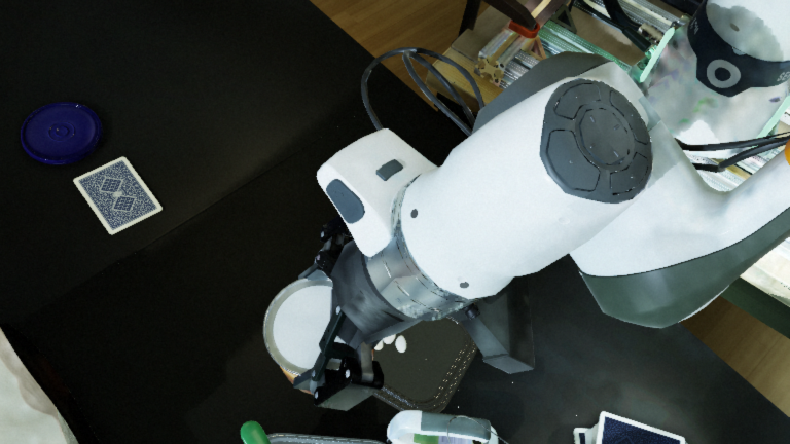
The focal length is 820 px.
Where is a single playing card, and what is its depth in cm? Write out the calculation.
Position in the image: (123, 206)
Opposite edges: (93, 211), (140, 178)
Apparent size = √((140 - 93)² + (211 - 178)²) = 57 px
Real size ≈ 6.4 cm
Distance = focal length × real size / apparent size = 820 × 6.4 / 57 = 92.1 cm
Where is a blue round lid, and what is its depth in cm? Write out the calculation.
Position in the image: (56, 125)
Opposite edges: (20, 133), (102, 133)
Apparent size = 102 - 20 = 82 px
Real size ≈ 8.9 cm
Distance = focal length × real size / apparent size = 820 × 8.9 / 82 = 89.0 cm
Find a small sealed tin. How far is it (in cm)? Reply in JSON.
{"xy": [273, 349], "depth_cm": 65.9}
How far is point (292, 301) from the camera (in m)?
0.677
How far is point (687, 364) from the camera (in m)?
0.891
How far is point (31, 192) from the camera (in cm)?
89.8
